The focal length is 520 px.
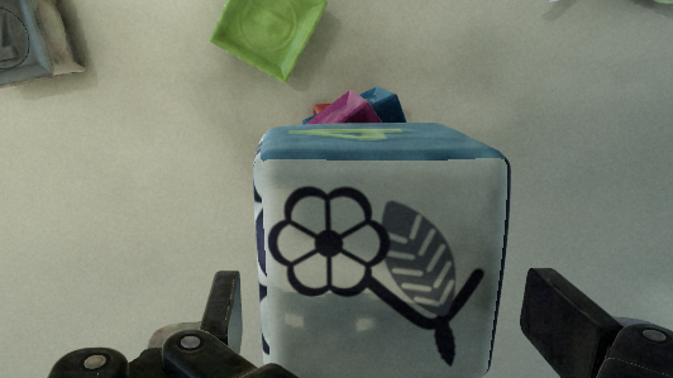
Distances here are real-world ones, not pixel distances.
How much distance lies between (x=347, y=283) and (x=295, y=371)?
36 mm

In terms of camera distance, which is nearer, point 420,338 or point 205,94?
point 420,338

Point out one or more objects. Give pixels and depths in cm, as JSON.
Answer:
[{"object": "yellow-green cube", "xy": [271, 13], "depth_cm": 32.1}]

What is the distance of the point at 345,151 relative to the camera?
0.159 metres

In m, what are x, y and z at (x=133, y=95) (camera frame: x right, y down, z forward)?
(-0.151, -0.068, 0.374)

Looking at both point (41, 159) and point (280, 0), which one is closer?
point (280, 0)

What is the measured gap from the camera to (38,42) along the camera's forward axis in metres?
0.307

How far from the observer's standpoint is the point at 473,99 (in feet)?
1.318

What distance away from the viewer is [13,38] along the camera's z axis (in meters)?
0.308

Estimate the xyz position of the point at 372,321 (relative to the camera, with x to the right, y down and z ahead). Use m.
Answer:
(0.011, 0.044, 0.167)

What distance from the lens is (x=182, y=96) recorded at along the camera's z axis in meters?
0.378

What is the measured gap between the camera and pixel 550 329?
14.6 cm

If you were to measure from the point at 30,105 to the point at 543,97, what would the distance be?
1.247 ft

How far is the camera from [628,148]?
16.72 inches

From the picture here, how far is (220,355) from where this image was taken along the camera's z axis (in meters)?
0.101

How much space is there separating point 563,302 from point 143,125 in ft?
1.067

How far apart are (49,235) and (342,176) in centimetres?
33.6
